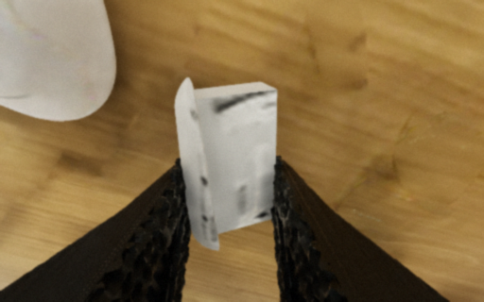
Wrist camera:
The depth of the white battery pack is 63 mm.
The estimated width of the white battery pack is 30 mm.
